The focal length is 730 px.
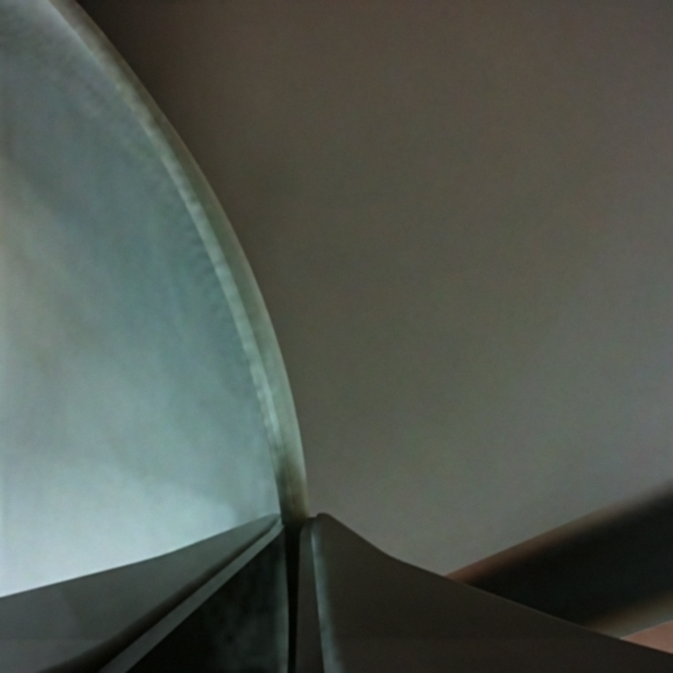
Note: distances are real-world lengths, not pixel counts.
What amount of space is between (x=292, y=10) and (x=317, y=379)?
0.235 feet

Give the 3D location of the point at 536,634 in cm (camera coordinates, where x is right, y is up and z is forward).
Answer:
(0.8, -1.2, 2.8)

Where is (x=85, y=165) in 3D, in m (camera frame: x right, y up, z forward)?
(-0.036, 0.024, 0.104)

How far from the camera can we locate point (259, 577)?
2.25 inches

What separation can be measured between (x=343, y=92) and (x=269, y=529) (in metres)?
0.094

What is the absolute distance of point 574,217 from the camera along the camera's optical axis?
130mm

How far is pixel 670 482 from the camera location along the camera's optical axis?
13.3cm

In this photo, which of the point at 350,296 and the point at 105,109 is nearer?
the point at 105,109

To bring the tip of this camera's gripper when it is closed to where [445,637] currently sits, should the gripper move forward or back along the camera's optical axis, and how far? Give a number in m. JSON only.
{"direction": "back", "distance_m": 0.062}

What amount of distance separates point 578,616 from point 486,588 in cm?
2.0

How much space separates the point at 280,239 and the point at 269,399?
3.04 inches

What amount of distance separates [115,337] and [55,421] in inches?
0.73

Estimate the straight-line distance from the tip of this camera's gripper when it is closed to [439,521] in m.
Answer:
0.065

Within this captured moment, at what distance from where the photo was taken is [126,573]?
4.3cm

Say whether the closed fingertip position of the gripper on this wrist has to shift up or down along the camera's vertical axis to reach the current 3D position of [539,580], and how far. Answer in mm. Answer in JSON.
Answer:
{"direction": "down", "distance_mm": 21}

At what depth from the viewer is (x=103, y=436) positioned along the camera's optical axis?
0.362 ft

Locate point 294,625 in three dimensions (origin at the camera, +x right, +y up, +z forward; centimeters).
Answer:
(-0.4, -3.1, 7.8)

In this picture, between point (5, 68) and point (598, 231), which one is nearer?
point (5, 68)

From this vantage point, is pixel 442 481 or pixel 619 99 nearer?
pixel 619 99

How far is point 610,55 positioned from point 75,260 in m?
0.093

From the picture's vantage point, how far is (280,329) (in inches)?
5.97

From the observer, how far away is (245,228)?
0.491 feet

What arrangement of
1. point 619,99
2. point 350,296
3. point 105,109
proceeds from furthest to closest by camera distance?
point 350,296 > point 619,99 > point 105,109

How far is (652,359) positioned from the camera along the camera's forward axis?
0.131 m

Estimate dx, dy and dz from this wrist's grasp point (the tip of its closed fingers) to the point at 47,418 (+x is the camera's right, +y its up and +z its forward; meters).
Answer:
(-0.040, 0.013, 0.024)

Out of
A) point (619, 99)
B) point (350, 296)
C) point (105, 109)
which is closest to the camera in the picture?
point (105, 109)

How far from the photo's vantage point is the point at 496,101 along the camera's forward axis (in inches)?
5.14
